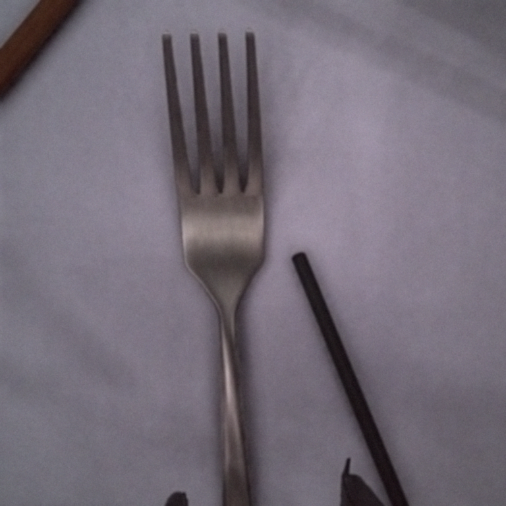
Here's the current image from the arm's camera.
Q1. Find the depth of the black chopstick at (344, 369).
A1. 12.0 centimetres.

Q2. How should I move — left/right, up/down — so the gripper aims at the steel fork?
A2. Left: 1.3 centimetres; up: 4.3 centimetres.

Q3. Are the gripper and the black chopstick at (344, 369) aligned to within 1.7 centimetres? (yes/no)
A3. No.

Q4. Tell me the along-axis distance from the gripper's tips to the steel fork.
A4. 4.2 centimetres.

Q5. How much reach is still needed along the approach axis to get level with the spot at pixel (306, 267)?
A5. 3.9 centimetres.

Q6. Teleop check — nudging the hand 1 centimetre forward, would it still be short of the spot at pixel (355, 392)? (yes/no)
A6. Yes.

Q7. Is the spot at pixel (355, 392) on the gripper's right or left side?
A7. Right.

Q8. In the image from the wrist camera, what shift lines the gripper up on the spot at pixel (306, 267)?
A8. Right: 1.4 centimetres; up: 4.0 centimetres.

